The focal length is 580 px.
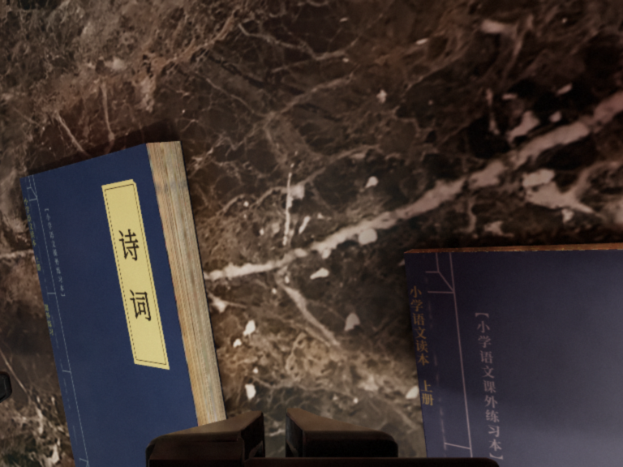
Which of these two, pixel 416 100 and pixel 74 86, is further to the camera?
pixel 74 86

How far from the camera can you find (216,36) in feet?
0.810

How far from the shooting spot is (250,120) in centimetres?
24.4

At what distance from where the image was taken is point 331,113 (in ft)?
0.730

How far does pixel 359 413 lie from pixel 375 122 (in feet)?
0.382

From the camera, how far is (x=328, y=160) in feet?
0.743

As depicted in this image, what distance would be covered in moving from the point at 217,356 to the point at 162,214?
74 mm

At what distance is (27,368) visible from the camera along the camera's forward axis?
0.381 meters

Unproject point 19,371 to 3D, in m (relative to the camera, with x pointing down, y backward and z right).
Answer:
(0.095, -0.388, -0.200)

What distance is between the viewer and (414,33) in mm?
200

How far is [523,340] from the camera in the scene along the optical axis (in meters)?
0.186

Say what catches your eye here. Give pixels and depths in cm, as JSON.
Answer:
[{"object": "dark blue book", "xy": [108, 341], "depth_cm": 30.3}]

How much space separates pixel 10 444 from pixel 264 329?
0.896 feet

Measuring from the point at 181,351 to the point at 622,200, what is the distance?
0.186 m

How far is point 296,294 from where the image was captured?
0.246 m

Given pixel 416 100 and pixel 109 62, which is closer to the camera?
pixel 416 100

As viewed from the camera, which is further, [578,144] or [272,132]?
[272,132]

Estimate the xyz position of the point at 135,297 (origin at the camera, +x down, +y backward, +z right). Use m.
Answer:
(0.031, -0.279, -0.086)
